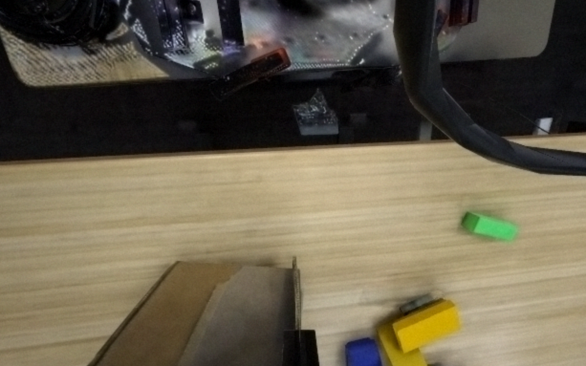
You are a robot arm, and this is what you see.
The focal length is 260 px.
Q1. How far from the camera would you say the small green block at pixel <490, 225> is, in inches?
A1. Close to 9.9 inches.

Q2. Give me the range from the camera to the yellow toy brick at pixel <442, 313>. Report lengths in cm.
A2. Estimated at 25.7 centimetres.

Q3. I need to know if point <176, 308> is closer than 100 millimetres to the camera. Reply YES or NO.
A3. NO

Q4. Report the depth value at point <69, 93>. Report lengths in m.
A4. Point <69, 93> sits about 0.993 metres away.

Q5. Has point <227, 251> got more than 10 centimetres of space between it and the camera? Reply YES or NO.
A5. YES

